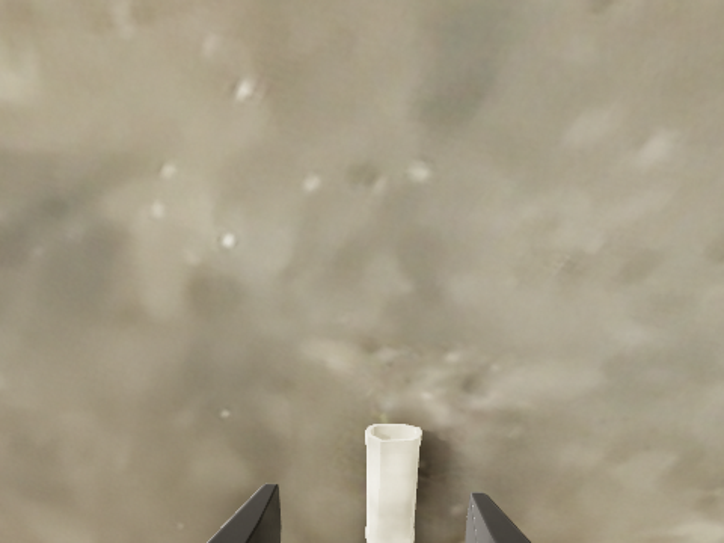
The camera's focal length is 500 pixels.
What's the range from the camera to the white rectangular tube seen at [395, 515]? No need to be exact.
Looks like 12 cm.

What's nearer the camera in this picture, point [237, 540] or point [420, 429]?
I'd say point [237, 540].

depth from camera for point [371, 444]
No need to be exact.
Close to 11 cm.

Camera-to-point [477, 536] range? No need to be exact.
Estimated at 9 cm.

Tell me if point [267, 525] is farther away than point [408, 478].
no

